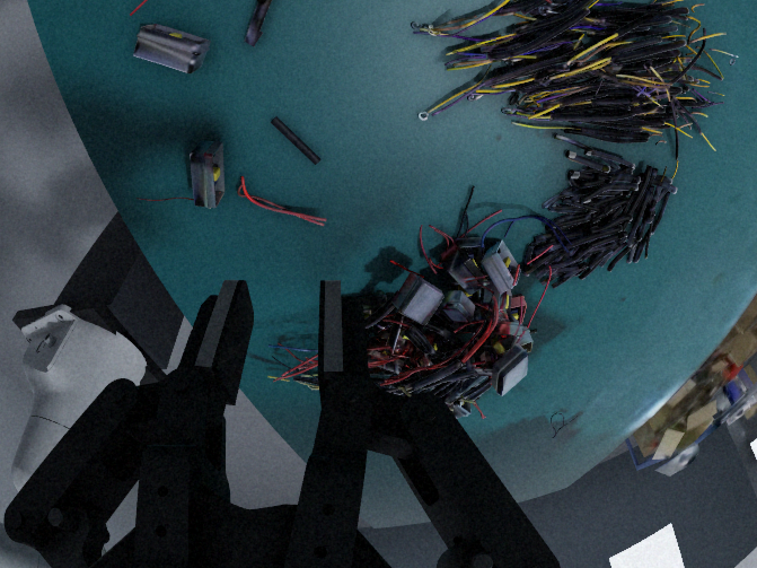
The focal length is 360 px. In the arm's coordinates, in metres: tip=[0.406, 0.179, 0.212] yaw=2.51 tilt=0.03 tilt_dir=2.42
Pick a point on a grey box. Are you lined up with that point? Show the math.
Grey box: at (413, 297)
Spot straight below the gripper: (308, 128)
Gap right in the image: about 0.082 m
Gap up in the image: about -0.121 m
Image right, in the arm's axes = (cos(yaw), sin(yaw)) = (cos(2.51), sin(2.51)) = (-0.807, 0.590)
Image up, in the arm's axes = (-sin(yaw), cos(yaw)) = (-0.590, -0.807)
Move = gap right * image right + gap up * image up = 0.082 * (-0.807, 0.590) + (-0.121) * (-0.590, -0.807) = (0.005, 0.146) m
Goal = tip + move = (0.406, 0.179) + (0.005, 0.146) = (0.411, 0.325) m
Length of the move = sqrt(0.005^2 + 0.146^2) = 0.146 m
Lined up (within 0.02 m)? 0.146 >= 0.02, so no
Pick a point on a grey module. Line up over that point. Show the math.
Grey module: at (188, 57)
Spot straight below the gripper: (308, 128)
Gap right in the image: about -0.072 m
Gap up in the image: about 0.066 m
Image right, in the arm's axes = (cos(yaw), sin(yaw)) = (cos(2.51), sin(2.51)) = (-0.807, 0.590)
Image up, in the arm's axes = (-sin(yaw), cos(yaw)) = (-0.590, -0.807)
Move = gap right * image right + gap up * image up = -0.072 * (-0.807, 0.590) + 0.066 * (-0.590, -0.807) = (0.019, -0.096) m
Goal = tip + move = (0.406, 0.179) + (0.019, -0.096) = (0.425, 0.083) m
Length of the move = sqrt(0.019^2 + (-0.096)^2) = 0.098 m
Lined up already (within 0.02 m)? 0.098 >= 0.02, so no
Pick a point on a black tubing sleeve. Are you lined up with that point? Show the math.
Black tubing sleeve: at (251, 38)
Spot straight below the gripper: (308, 128)
Gap right in the image: about -0.036 m
Gap up in the image: about 0.071 m
Image right, in the arm's axes = (cos(yaw), sin(yaw)) = (cos(2.51), sin(2.51)) = (-0.807, 0.590)
Image up, in the arm's axes = (-sin(yaw), cos(yaw)) = (-0.590, -0.807)
Move = gap right * image right + gap up * image up = -0.036 * (-0.807, 0.590) + 0.071 * (-0.590, -0.807) = (-0.013, -0.079) m
Goal = tip + move = (0.406, 0.179) + (-0.013, -0.079) = (0.393, 0.100) m
Length of the move = sqrt((-0.013)^2 + (-0.079)^2) = 0.080 m
Lined up (within 0.02 m)? 0.080 >= 0.02, so no
